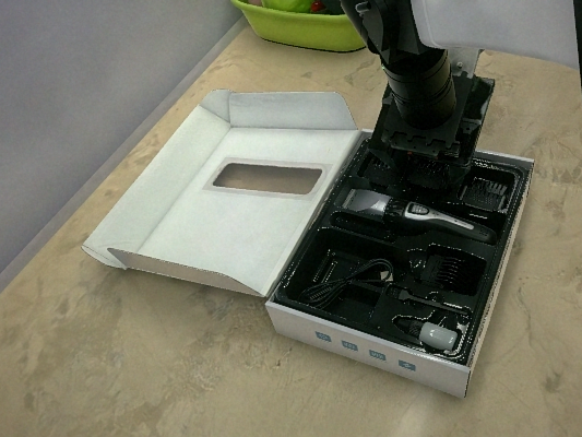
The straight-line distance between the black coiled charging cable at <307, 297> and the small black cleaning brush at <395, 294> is 4.1 in.
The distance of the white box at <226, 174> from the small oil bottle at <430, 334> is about 14.0 in.
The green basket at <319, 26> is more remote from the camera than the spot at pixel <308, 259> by 10.5 in.
